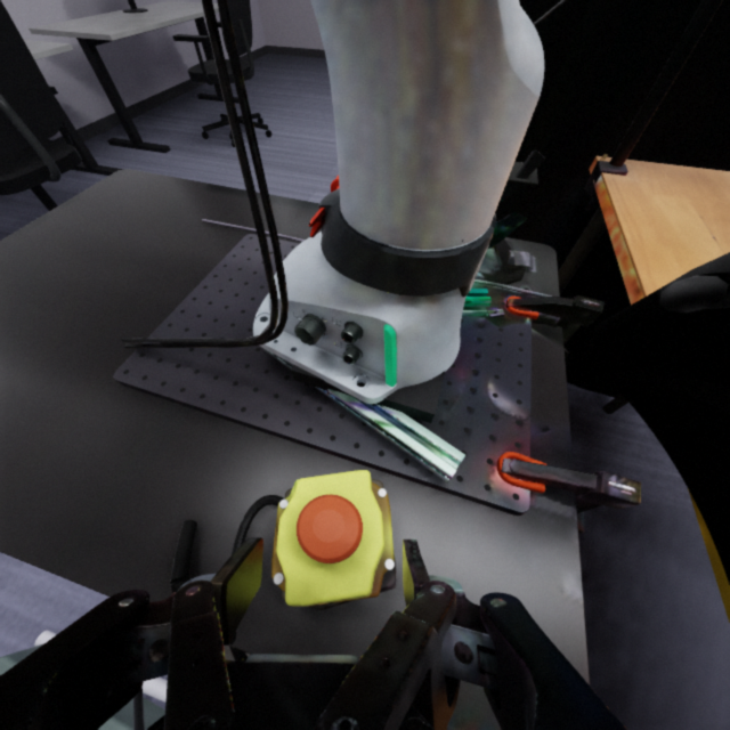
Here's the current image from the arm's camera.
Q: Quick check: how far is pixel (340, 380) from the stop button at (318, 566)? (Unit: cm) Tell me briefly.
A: I get 14.7 cm.
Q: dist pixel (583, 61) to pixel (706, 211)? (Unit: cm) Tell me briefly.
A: Approximately 38.4 cm.
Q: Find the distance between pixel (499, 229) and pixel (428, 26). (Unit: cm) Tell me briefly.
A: My estimate is 34.9 cm.
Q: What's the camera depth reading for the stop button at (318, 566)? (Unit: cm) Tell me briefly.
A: It's 20.5 cm away.
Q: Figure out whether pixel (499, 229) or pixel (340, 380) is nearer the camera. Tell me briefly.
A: Pixel (340, 380) is in front.
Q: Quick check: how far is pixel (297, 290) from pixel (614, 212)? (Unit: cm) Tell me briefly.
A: Straight line: 63.6 cm.
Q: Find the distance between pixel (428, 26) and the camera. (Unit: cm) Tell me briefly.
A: Roughly 11.2 cm.
